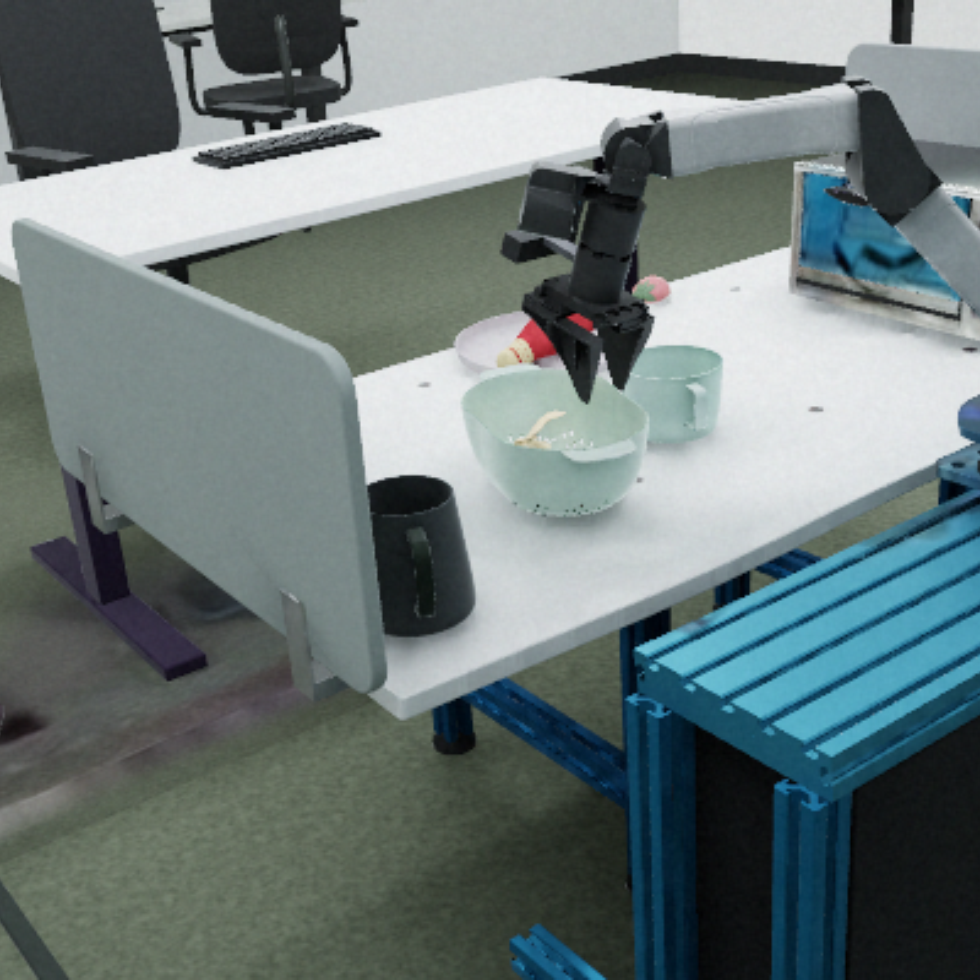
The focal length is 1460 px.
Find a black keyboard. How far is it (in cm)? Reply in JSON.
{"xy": [292, 140], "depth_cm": 286.8}
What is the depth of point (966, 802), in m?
1.293
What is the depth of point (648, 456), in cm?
172.0
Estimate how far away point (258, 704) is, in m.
2.389
